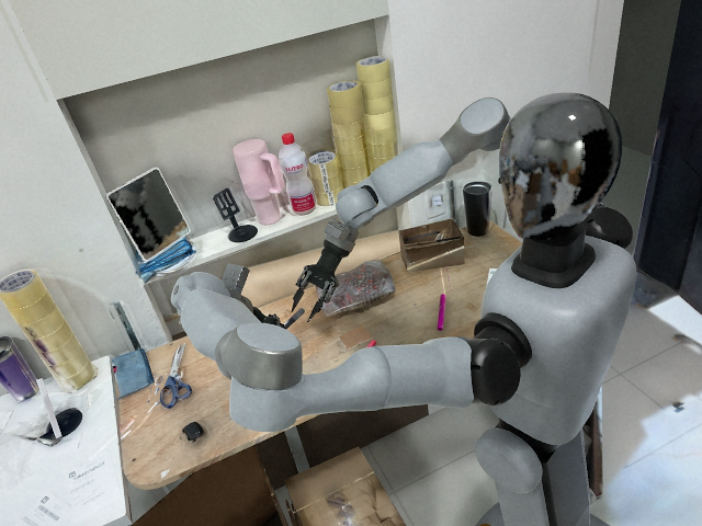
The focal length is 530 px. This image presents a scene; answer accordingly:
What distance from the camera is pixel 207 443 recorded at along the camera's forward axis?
3.970ft

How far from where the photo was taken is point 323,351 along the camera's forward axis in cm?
139.7

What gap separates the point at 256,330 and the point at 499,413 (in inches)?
24.83

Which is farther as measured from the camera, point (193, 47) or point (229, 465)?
point (229, 465)

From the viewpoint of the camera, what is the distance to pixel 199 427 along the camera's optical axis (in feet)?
4.019

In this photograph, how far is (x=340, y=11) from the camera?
1.310 meters

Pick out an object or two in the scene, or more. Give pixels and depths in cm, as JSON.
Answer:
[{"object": "standing mirror", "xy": [146, 215], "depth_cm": 139.7}, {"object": "small brown cardboard box", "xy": [420, 240], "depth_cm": 166.2}, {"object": "pink bottle", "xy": [263, 196], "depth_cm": 149.5}]

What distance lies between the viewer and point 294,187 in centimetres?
152.1

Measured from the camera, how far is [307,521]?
4.577 ft

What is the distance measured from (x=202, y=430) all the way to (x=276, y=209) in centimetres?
64.9

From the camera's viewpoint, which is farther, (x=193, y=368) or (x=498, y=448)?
(x=193, y=368)

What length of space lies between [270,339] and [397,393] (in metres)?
0.193

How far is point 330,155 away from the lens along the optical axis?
1.582 meters

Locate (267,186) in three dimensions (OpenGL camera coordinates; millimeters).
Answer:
(-236, 215, -1484)

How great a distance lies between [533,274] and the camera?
2.821 feet

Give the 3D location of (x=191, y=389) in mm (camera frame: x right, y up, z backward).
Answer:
(-406, -322, -1339)

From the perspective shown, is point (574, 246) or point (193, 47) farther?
point (193, 47)

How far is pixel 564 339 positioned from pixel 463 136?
540mm
